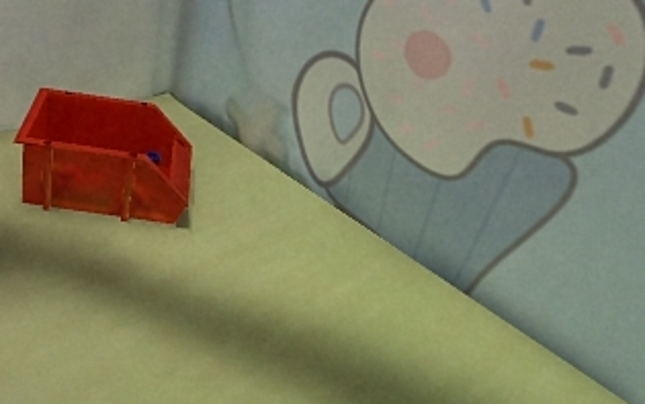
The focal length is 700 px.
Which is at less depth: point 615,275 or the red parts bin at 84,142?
Point 615,275.
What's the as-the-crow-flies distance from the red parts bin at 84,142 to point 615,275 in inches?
18.7 in.
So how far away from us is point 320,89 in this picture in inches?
28.8 in.
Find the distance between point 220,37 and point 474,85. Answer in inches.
12.5 in.
